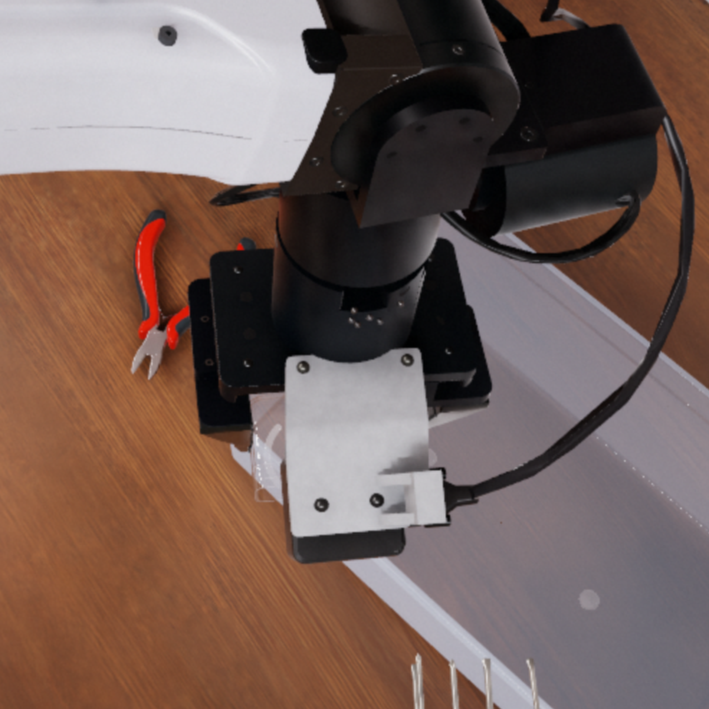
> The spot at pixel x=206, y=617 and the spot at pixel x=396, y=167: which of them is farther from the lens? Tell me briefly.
That's the spot at pixel x=206, y=617.
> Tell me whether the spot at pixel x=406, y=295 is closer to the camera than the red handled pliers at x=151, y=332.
yes
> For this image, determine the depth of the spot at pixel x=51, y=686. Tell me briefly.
I'd estimate 672 mm.
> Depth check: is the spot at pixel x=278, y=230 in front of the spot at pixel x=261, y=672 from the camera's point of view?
yes
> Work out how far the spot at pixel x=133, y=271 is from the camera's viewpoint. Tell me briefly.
780 mm from the camera.
